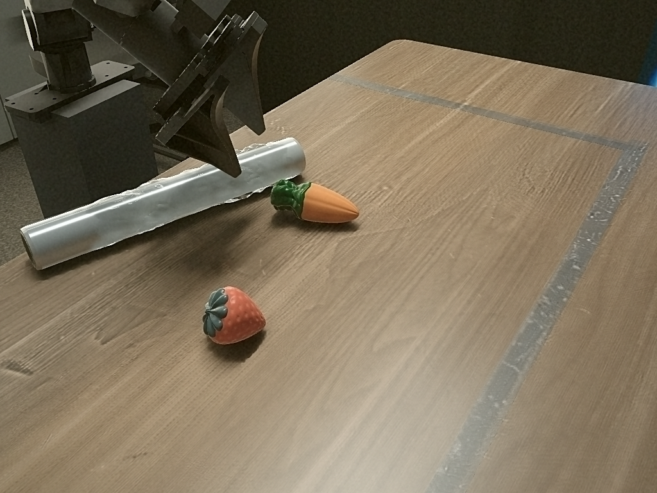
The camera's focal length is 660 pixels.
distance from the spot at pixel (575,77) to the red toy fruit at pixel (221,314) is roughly 0.723 metres
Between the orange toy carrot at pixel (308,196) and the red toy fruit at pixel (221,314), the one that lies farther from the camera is the orange toy carrot.
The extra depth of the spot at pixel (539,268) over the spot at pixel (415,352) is 0.084 metres.
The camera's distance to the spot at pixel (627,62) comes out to 2.070 metres.
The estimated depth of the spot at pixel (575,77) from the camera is 0.989 metres.
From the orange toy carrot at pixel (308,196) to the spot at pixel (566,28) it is 1.767 metres.
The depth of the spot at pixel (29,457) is 0.459 metres.
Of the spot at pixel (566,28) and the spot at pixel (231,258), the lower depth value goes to the spot at pixel (231,258).
